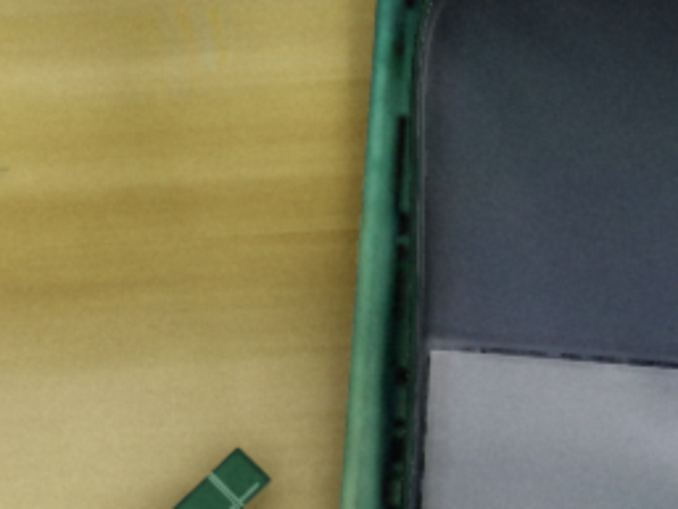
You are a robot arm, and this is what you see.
What's the distance from my viewpoint to the small green box near x=220, y=489 (cm)?
around 29.0 cm
Give me the range from the camera to the point at x=531, y=127. Give it in cm.
around 30.0 cm
Distance, the point at x=531, y=127 to the point at x=576, y=43 (cm)?
around 2.3 cm
What's the range from the camera to the point at x=418, y=441 (cm)?
around 28.5 cm
how far away is the point at x=312, y=278 from the camera in this shot
Give it in cm.
around 32.3 cm
How distant is the small green box near x=220, y=489 from the point at x=312, y=278 (cm)?
around 6.2 cm
